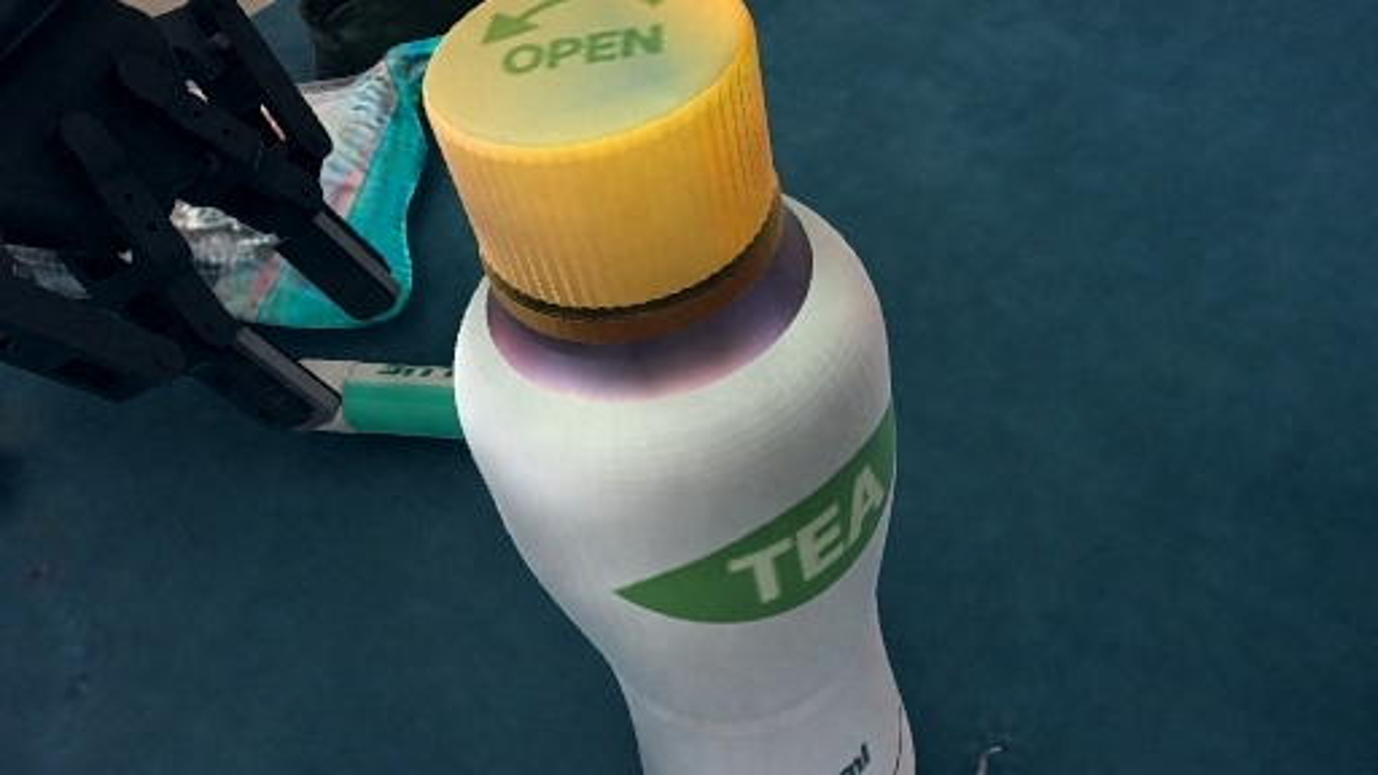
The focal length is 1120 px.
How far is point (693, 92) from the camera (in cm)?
11.5
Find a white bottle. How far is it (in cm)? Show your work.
Position in the image: (730, 579)
Endpoints: (490, 490), (895, 468)
Size in pixels = √((895 − 490)² + (490 − 468)²) = 406 px
Real size ≈ 5.8 cm
Depth = focal length × real size ÷ size in pixels = 1120 × 5.8 ÷ 406 = 16.0 cm
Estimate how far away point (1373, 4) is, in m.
0.45
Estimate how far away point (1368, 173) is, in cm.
38.9
